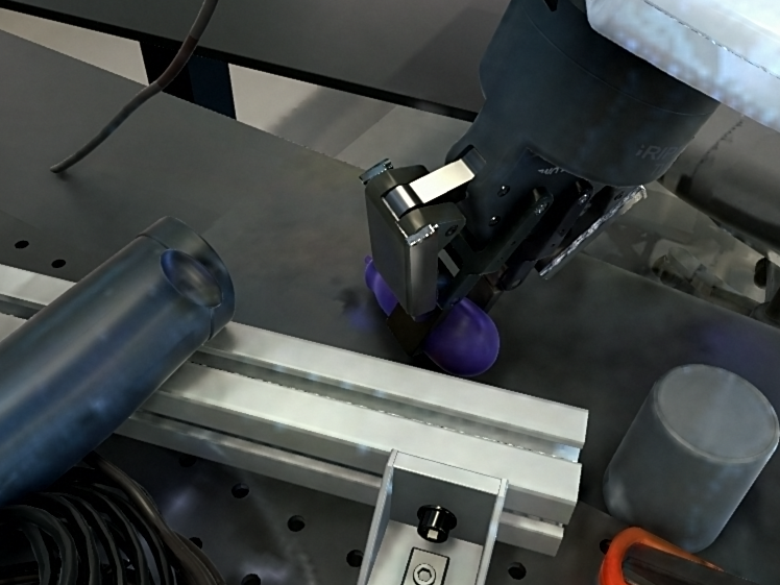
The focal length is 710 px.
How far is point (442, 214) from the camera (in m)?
0.230
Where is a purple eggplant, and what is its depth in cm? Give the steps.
Location: (448, 343)
Endpoints: (443, 369), (489, 317)
Apparent span = sqrt((489 - 443)^2 + (369 - 317)^2) = 69 px
Actual span: about 3.0 cm
Distance from the camera = focal length * actual span / apparent span = 710 * 3.0 / 69 = 30.9 cm
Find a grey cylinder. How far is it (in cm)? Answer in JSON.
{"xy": [682, 479], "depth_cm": 24.3}
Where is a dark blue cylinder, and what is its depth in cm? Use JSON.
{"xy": [65, 388], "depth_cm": 21.1}
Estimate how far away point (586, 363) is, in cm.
33.9
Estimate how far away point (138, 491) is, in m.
0.219
